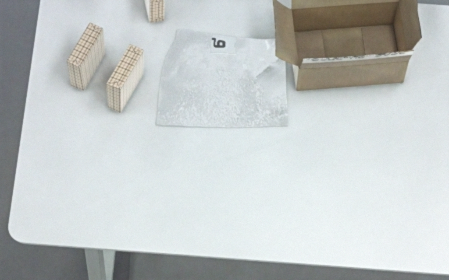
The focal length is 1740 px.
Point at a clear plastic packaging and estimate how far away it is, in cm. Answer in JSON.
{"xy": [255, 88], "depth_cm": 353.7}
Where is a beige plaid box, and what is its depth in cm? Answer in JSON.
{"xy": [83, 57], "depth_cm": 344.9}
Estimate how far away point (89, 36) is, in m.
3.471
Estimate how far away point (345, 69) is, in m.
3.469
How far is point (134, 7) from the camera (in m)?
3.622
